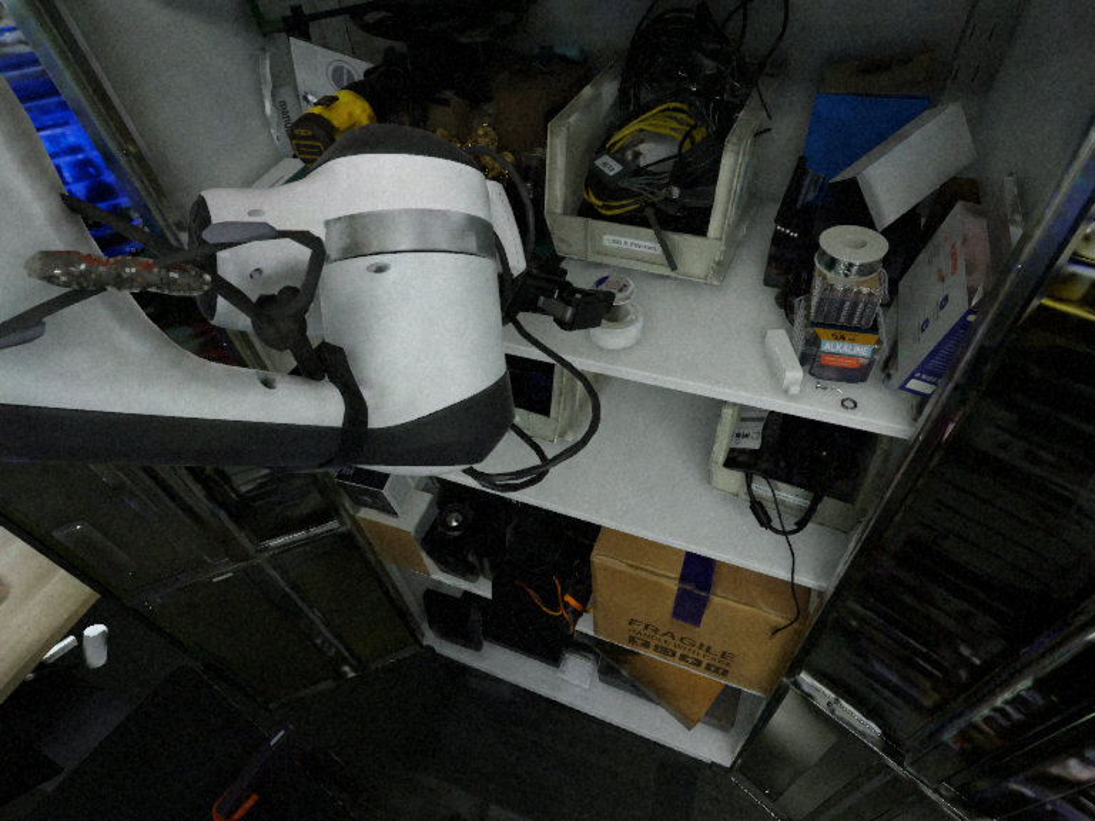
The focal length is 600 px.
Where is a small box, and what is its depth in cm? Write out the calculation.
Location: (910, 173)
Edges: (841, 216), (966, 124)
Span in the image = sqrt((966 - 841)**2 + (216 - 124)**2) = 155 px
Real span ~ 15.1 cm
Depth = focal length * real span / span in the image = 600 * 15.1 / 155 = 58.5 cm
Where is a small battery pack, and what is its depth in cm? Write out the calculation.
Location: (827, 301)
Edges: (810, 296), (888, 298)
Span in the image = sqrt((888 - 810)**2 + (298 - 296)**2) = 78 px
Real span ~ 7.1 cm
Depth = focal length * real span / span in the image = 600 * 7.1 / 78 = 54.6 cm
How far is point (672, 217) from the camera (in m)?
0.695
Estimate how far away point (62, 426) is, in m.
0.169
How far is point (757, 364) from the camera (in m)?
0.631
